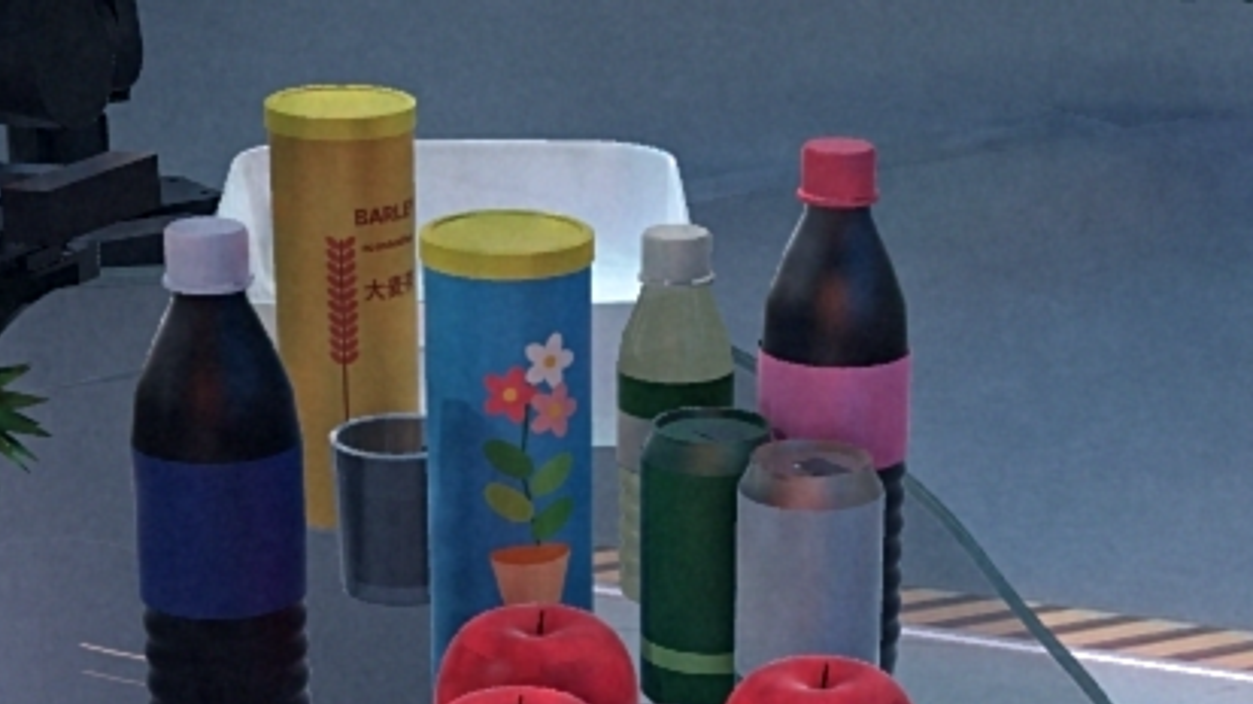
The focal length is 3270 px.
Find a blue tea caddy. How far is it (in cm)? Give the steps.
Pixel: (508, 459)
Edge pixels: (427, 449), (590, 449)
Apparent size = 590 - 427 = 163 px
Actual size ~ 6.4 cm
Depth = focal length * actual size / apparent size = 3270 * 6.4 / 163 = 128.4 cm
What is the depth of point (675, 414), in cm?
132.3
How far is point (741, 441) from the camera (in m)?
1.290
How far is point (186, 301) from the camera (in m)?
1.176
